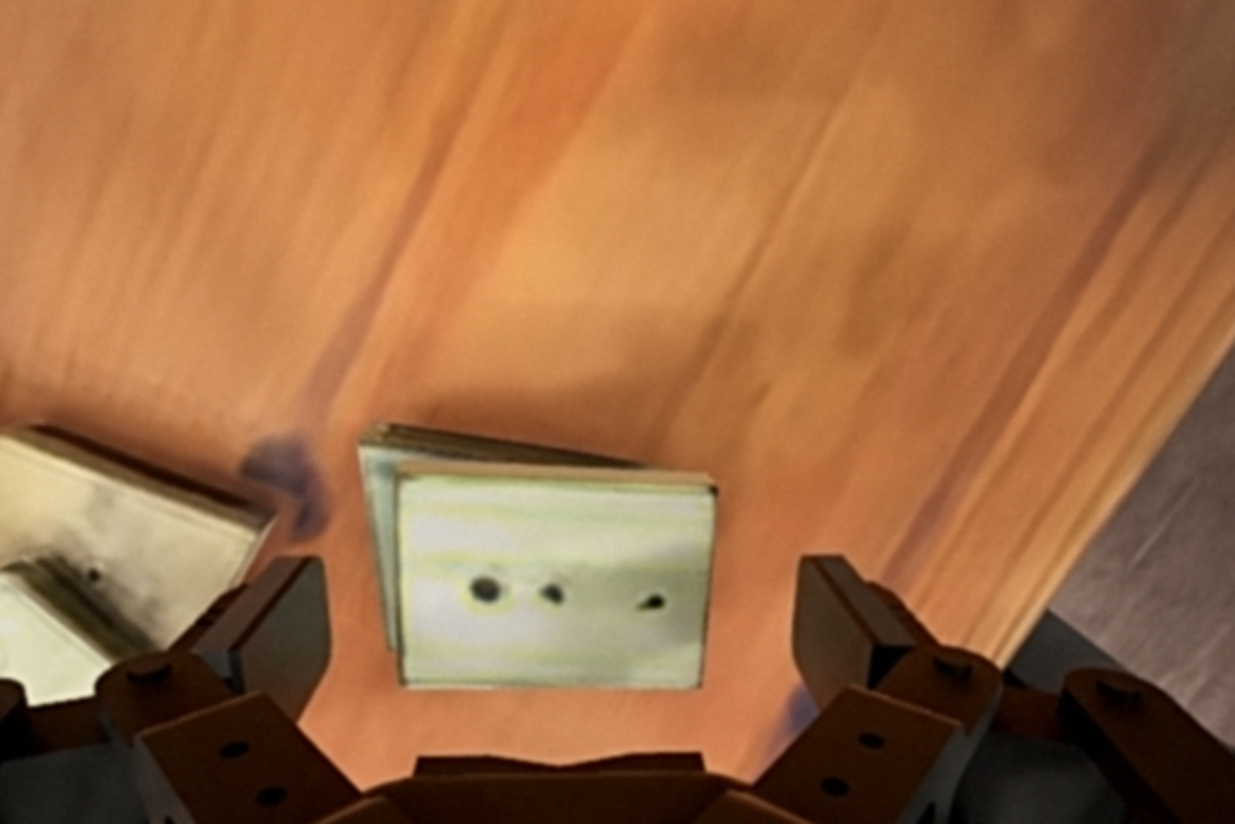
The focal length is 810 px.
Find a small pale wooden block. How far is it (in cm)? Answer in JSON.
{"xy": [460, 546], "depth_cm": 16.2}
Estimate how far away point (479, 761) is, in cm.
8.7
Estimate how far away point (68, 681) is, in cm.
17.3
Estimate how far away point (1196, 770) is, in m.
0.085
